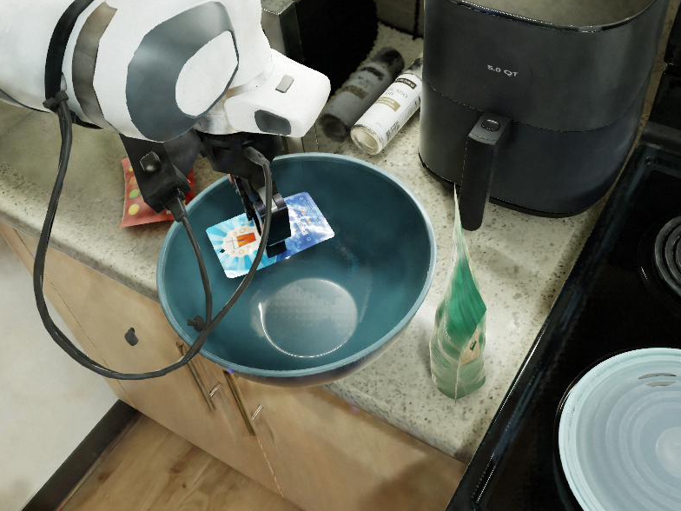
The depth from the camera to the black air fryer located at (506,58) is 30.5 inches.
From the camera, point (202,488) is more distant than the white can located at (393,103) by 25.3 inches.
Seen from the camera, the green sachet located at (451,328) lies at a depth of 27.3 inches.
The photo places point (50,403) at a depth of 59.8 inches.
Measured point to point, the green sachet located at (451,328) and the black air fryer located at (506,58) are 11.8 inches apart.
